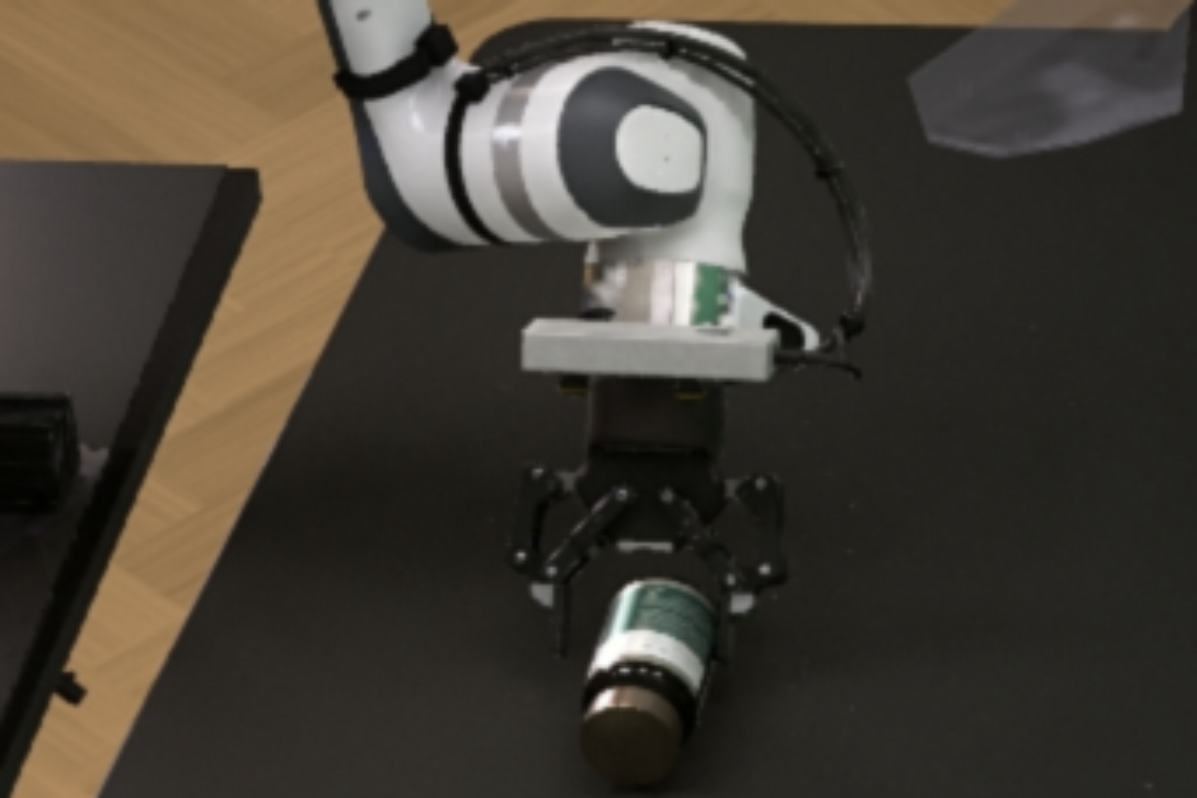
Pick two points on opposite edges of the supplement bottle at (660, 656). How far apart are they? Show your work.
Real size: about 6.1 cm
Edges: (602, 637), (709, 672)
Size in pixels = sqrt((709 - 602)^2 + (672 - 637)^2) = 113 px
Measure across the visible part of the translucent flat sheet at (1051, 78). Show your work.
Real size: about 16.6 cm
Edges: (906, 78), (1183, 78)
Size in pixels = 1183 - 906 = 277 px
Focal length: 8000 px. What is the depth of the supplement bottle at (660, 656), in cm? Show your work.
Depth = focal length * real size / size in pixels = 8000 * 6.1 / 113 = 431.9 cm
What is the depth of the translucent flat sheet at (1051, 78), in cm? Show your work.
Depth = focal length * real size / size in pixels = 8000 * 16.6 / 277 = 479.4 cm
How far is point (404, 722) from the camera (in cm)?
438.2
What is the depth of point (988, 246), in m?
4.695
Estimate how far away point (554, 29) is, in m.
4.939
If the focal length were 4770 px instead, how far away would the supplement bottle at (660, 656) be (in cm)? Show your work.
Depth = focal length * real size / size in pixels = 4770 * 6.1 / 113 = 257.5 cm
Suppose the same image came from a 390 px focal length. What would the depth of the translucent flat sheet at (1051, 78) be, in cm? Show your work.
Depth = focal length * real size / size in pixels = 390 * 16.6 / 277 = 23.4 cm
